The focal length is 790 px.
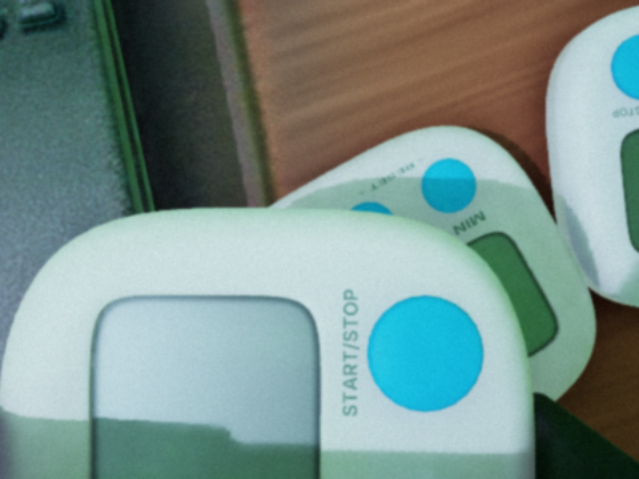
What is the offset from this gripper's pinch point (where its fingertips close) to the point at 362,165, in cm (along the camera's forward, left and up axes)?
(5.6, -1.6, 4.0)

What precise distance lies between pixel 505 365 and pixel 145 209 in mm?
92

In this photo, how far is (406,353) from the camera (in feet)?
0.302

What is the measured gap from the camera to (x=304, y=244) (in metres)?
0.093

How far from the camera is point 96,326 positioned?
3.67 inches

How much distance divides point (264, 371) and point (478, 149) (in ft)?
0.287

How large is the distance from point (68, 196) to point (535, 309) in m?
0.096

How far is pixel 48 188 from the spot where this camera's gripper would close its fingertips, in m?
0.062

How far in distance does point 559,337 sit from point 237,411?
9.3cm

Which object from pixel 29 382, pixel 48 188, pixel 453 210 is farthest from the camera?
pixel 453 210

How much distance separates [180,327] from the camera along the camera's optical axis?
0.308ft

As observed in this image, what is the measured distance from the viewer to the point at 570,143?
168mm

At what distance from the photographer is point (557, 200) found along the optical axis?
0.576 ft

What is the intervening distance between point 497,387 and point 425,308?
0.013 meters

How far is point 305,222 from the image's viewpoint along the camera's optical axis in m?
0.095

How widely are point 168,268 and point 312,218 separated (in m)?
0.018

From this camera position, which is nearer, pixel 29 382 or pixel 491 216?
pixel 29 382

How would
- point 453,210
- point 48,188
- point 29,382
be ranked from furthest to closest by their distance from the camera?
point 453,210 > point 48,188 > point 29,382

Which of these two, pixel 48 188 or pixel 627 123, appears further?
pixel 627 123

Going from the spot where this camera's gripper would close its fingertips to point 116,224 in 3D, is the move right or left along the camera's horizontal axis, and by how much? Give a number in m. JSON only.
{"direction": "left", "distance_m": 0.018}

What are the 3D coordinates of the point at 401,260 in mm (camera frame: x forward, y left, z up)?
(94, -10, -2)

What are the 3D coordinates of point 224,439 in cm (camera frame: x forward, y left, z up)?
(9.4, 1.1, -2.4)

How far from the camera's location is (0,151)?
0.139 metres

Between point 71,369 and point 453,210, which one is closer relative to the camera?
point 71,369

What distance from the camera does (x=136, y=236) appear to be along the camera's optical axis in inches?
3.67

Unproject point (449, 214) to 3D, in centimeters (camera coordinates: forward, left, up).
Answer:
(16.4, -2.7, 0.5)
